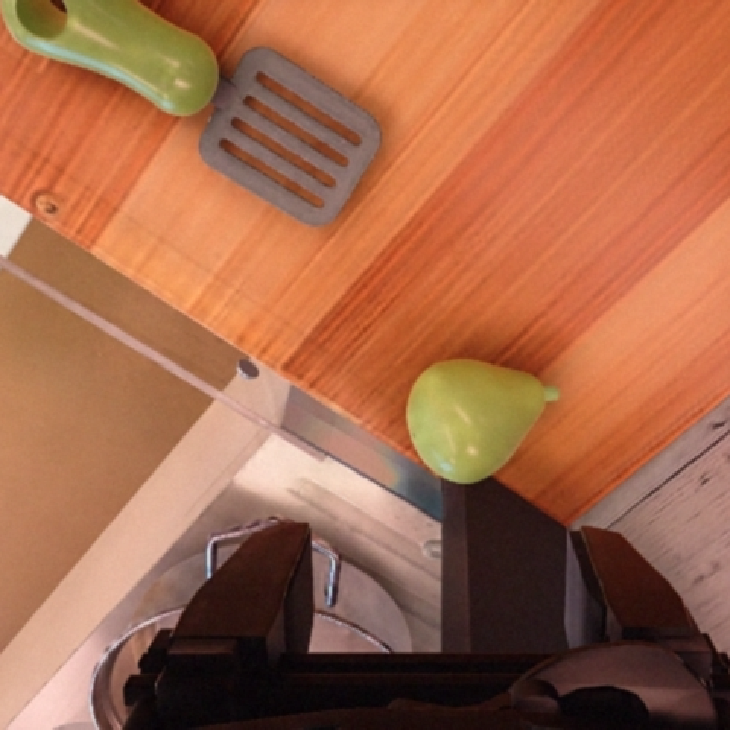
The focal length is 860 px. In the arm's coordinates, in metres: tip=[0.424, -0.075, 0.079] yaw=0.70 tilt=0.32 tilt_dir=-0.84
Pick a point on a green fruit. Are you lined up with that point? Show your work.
Green fruit: at (478, 434)
Where the gripper would land: (440, 438)
Gap right in the picture ≈ 0.010 m
Gap up in the picture ≈ 0.002 m
Picture right, in the arm's axes = (cos(yaw), sin(yaw)) = (cos(0.70), sin(0.70)) = (0.765, 0.644)
Picture up, in the arm's axes = (-sin(yaw), cos(yaw)) = (-0.644, 0.765)
Move = gap right × picture right + gap up × picture up = 0.010 × (0.765, 0.644) + 0.002 × (-0.644, 0.765) = (0.006, 0.008) m
New position = tip + move = (0.424, -0.075) + (0.006, 0.008) = (0.430, -0.067) m
Distance to move = √(0.006² + 0.008²) = 0.010 m
Lined up (within 0.02 m)? 0.010 < 0.02, so yes
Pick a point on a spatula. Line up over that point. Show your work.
Spatula: at (186, 87)
Where the gripper would land: (440, 438)
Gap right in the picture ≈ -0.056 m
Gap up in the picture ≈ 0.086 m
Picture right, in the arm's axes = (cos(yaw), sin(yaw)) = (cos(0.70), sin(0.70)) = (0.765, 0.644)
Picture up, in the arm's axes = (-sin(yaw), cos(yaw)) = (-0.644, 0.765)
Move = gap right × picture right + gap up × picture up = -0.056 × (0.765, 0.644) + 0.086 × (-0.644, 0.765) = (-0.098, 0.030) m
New position = tip + move = (0.424, -0.075) + (-0.098, 0.030) = (0.326, -0.045) m
Distance to move = √((-0.098)² + 0.030²) = 0.102 m
Lined up already (within 0.02 m)? 0.102 ≥ 0.02, so no
